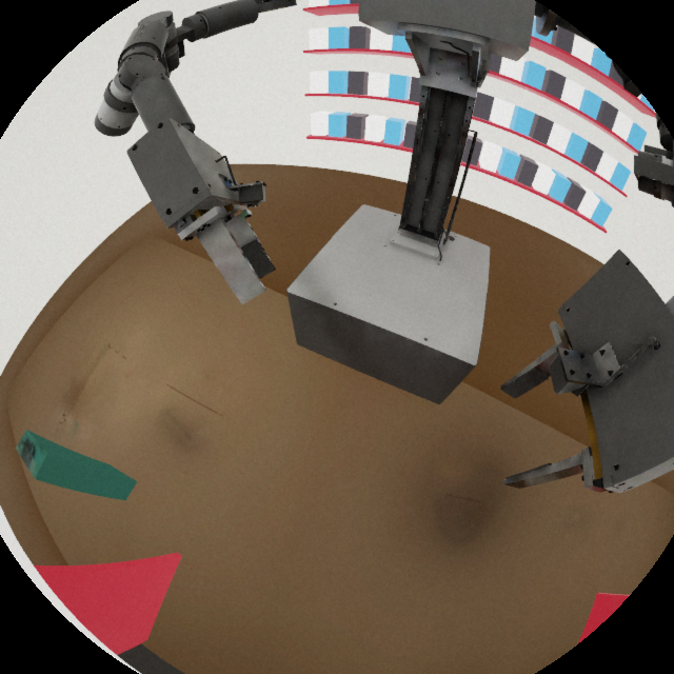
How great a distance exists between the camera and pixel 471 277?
2.554 feet

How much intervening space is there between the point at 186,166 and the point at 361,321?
0.56 m

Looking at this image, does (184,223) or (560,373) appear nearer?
(560,373)

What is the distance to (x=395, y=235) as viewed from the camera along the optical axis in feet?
2.83

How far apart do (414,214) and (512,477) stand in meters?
0.83

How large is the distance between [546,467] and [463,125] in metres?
0.74

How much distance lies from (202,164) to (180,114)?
0.09 meters

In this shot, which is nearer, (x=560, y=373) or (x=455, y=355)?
(x=560, y=373)

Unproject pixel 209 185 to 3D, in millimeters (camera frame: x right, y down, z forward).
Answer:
(-97, -114, 166)

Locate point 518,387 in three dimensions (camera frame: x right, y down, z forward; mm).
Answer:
(175, 48, 216)

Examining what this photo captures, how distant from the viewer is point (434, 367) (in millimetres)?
677

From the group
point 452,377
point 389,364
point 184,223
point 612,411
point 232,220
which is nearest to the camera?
point 612,411

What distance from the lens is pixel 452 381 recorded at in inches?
27.13

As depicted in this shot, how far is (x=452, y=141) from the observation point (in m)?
0.56

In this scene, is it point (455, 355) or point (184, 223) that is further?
point (455, 355)

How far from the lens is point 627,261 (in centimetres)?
11.1

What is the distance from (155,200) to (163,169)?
0.03 metres

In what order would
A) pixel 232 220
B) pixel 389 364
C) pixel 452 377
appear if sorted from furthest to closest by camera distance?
pixel 389 364 → pixel 452 377 → pixel 232 220

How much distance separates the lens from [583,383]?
116mm

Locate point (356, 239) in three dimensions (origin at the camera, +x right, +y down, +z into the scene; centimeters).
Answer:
(6.6, -32.9, 86.7)

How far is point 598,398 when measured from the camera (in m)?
0.11

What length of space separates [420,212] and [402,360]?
18.99 inches

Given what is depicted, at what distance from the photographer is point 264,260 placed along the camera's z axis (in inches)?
11.88
